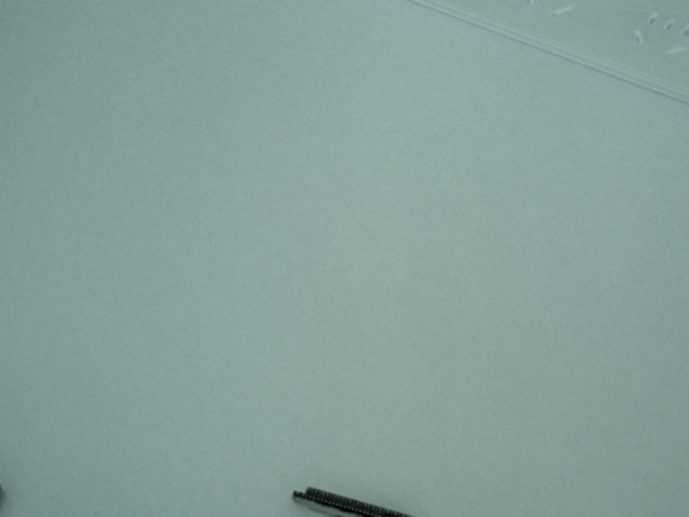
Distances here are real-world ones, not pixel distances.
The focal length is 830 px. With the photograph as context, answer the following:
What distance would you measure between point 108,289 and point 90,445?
45 mm

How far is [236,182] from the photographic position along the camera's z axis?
24.3 cm

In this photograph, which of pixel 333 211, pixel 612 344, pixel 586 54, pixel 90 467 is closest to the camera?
pixel 90 467

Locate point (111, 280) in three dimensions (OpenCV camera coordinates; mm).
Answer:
(-61, 6, 219)

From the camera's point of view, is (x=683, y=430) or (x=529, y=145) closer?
(x=683, y=430)

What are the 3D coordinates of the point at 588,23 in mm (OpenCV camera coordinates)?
(86, -83, 292)

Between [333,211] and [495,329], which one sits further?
[333,211]

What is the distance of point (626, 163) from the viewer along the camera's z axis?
25.1 cm

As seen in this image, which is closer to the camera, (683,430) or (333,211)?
(683,430)

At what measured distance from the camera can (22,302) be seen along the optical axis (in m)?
0.215

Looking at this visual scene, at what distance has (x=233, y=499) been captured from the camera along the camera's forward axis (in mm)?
181

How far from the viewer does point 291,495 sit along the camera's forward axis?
0.596ft

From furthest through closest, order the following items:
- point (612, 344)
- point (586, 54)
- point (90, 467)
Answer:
point (586, 54), point (612, 344), point (90, 467)

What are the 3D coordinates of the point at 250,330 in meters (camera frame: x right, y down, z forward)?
(-0.024, 0.018, 0.210)

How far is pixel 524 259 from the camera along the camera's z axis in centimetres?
22.6

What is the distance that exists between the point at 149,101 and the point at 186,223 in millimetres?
55

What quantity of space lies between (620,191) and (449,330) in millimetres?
74

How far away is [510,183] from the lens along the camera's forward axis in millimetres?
245

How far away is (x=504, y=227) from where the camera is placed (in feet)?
0.765

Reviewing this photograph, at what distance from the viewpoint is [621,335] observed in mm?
210

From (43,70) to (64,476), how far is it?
5.77 inches

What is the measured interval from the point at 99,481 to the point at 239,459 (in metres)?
0.030

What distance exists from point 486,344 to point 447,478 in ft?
0.125
